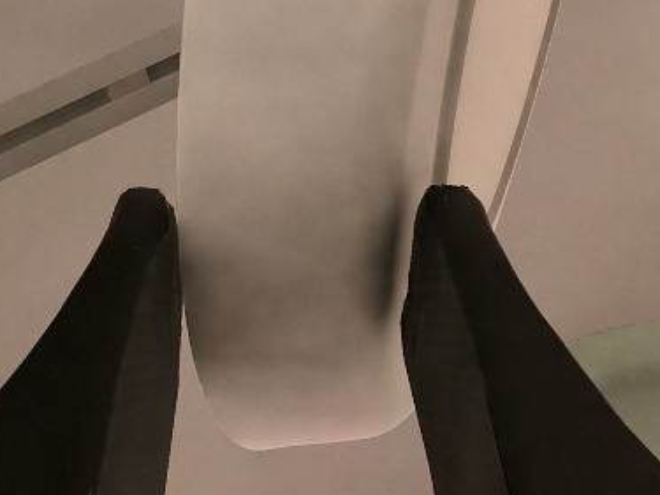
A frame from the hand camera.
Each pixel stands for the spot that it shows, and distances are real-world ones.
point-to-point distance the spot at [120, 224]–the spot at [648, 390] = 15 inches
the spot at [410, 90] camera distance = 5 inches
front-most of the spot at [630, 316], the spot at [497, 351] = the spot at [497, 351]
farther one between the spot at [120, 224] and the spot at [403, 384] = the spot at [403, 384]
